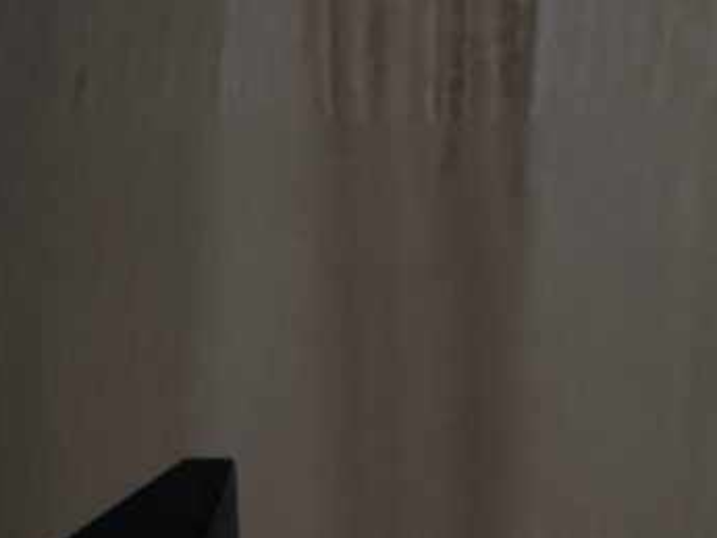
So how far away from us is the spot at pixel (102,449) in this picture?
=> 22.9 cm.
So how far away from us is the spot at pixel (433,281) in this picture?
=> 22.0 cm.
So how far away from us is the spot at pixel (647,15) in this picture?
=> 21.7 cm.
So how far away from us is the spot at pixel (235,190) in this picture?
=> 22.7 cm.
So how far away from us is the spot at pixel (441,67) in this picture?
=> 22.2 cm.
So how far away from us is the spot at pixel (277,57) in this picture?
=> 22.7 cm.
